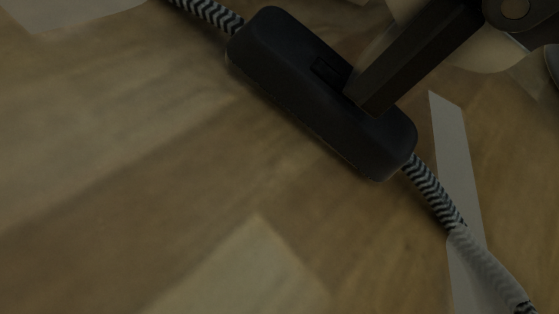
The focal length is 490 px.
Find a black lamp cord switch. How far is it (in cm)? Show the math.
Pixel: (263, 63)
Endpoints: (241, 27), (409, 158)
Apparent size = √((409 - 241)² + (158 - 27)²) = 213 px
True size ≈ 5.9 cm
Distance = focal length · true size / apparent size = 490 · 5.9 / 213 = 13.6 cm
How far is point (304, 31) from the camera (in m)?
0.138
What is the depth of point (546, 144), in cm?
22.7
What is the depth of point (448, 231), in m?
0.149
